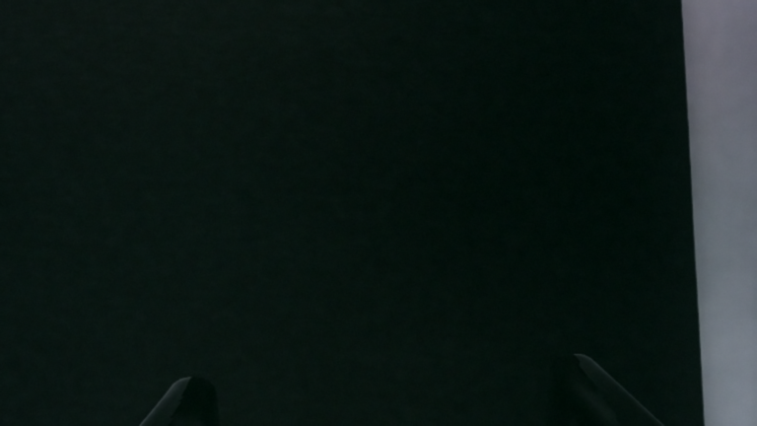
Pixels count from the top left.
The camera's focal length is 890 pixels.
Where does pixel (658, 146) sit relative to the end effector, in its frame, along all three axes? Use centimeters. 6.7 cm right, then 0.7 cm up, then 8.9 cm forward
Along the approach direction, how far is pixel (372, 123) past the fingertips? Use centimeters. 9.8 cm
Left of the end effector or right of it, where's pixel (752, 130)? right
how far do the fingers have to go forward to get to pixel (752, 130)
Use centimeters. 9.3 cm
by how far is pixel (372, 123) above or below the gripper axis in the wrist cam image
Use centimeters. 1.0 cm up
